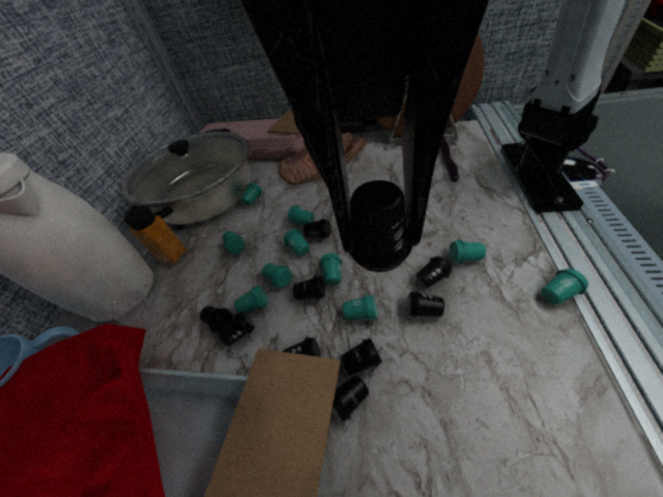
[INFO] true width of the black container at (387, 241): 2.6 centimetres
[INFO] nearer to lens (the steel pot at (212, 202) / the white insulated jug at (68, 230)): the white insulated jug
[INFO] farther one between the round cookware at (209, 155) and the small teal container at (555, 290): the round cookware
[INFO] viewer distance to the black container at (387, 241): 13.9 centimetres
